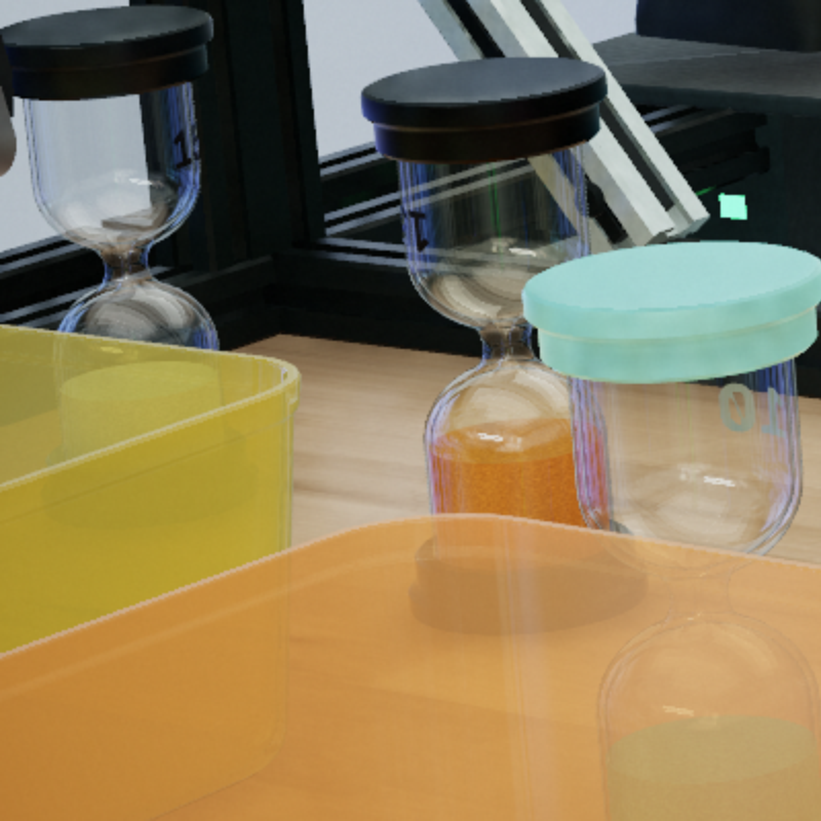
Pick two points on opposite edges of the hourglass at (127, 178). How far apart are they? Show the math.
Physical size ≈ 3.5 cm
Edges: (31, 181), (200, 177)
Apparent size = √((200 − 31)² + (181 − 177)²) = 169 px
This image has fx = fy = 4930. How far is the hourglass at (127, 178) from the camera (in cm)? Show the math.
Depth = focal length × physical size / apparent size = 4930 × 3.5 / 169 = 102.1 cm
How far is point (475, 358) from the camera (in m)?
1.139
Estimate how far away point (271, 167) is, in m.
1.168
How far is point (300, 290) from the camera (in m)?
1.175
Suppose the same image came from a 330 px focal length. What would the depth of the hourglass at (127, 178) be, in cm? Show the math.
Depth = focal length × physical size / apparent size = 330 × 3.5 / 169 = 6.8 cm
